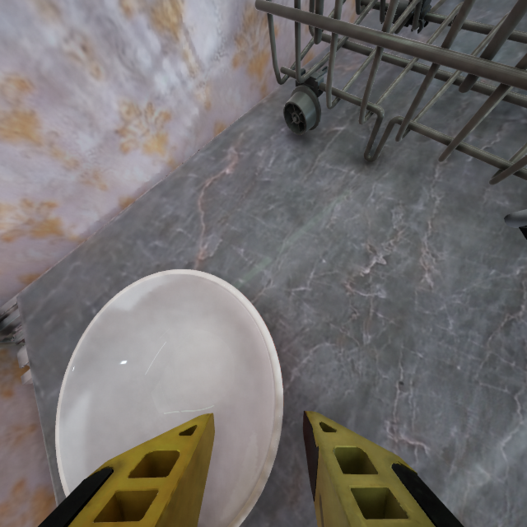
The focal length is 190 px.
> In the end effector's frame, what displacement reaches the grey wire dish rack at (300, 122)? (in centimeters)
right 3.6 centimeters, up 18.0 centimeters, forward 12.7 centimeters
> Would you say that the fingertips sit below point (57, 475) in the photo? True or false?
false
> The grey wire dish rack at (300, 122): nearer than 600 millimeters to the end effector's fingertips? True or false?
true
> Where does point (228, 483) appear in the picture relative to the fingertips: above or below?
below
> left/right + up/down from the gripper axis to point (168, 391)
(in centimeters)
left 6.3 centimeters, down 2.5 centimeters
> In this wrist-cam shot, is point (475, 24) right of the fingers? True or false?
true
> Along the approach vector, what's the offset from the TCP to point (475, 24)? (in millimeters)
101 millimeters
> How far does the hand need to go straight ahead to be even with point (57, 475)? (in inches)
1.4 inches
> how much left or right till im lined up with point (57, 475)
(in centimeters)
left 15.3 centimeters
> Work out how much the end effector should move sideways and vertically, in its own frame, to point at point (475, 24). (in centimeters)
right 15.7 centimeters, up 23.1 centimeters
